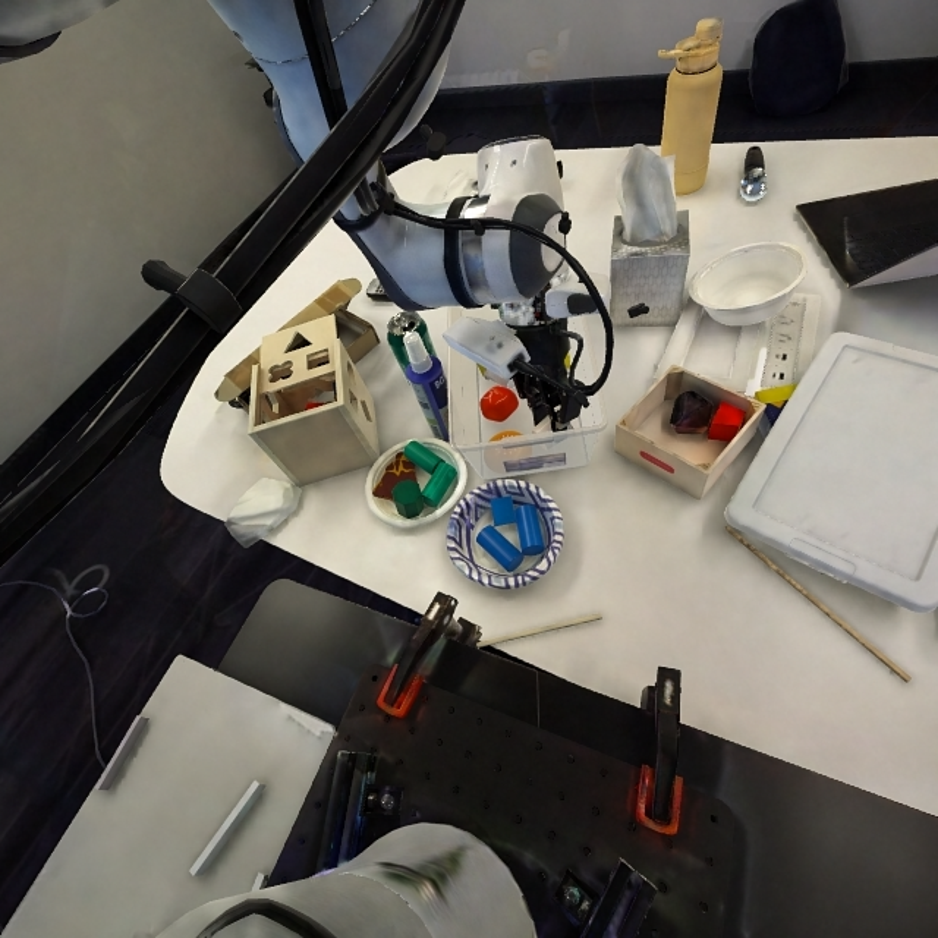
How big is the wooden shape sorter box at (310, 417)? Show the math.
Actual size: about 24.9 cm
Edge pixels: (282, 329), (329, 477)
Size in pixels = sqrt((329 - 282)^2 + (477 - 329)^2) = 155 px
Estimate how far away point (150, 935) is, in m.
0.38
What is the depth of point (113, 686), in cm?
151.2
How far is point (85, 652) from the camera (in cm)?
159.6
